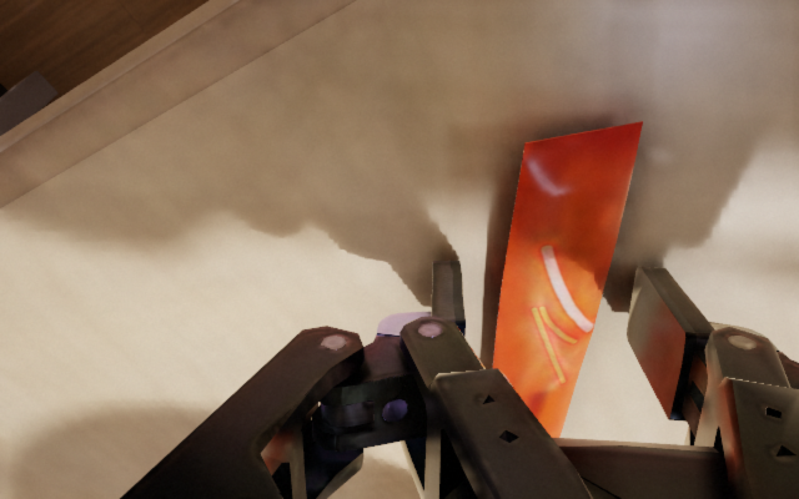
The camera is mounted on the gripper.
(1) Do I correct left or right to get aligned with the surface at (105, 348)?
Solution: left
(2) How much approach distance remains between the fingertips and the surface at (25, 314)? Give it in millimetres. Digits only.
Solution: 6
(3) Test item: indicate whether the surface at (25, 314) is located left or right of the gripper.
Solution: left
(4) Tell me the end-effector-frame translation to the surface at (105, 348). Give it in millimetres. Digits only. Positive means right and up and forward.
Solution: [-131, -27, 10]
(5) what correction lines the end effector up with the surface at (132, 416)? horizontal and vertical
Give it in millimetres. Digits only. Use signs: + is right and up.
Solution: [-133, -60]
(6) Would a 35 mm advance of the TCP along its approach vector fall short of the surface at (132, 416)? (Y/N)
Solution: N.
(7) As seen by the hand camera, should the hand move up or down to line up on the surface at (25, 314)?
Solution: down
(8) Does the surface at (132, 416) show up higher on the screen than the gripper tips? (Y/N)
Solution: N.
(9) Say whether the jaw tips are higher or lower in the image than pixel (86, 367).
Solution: Higher.
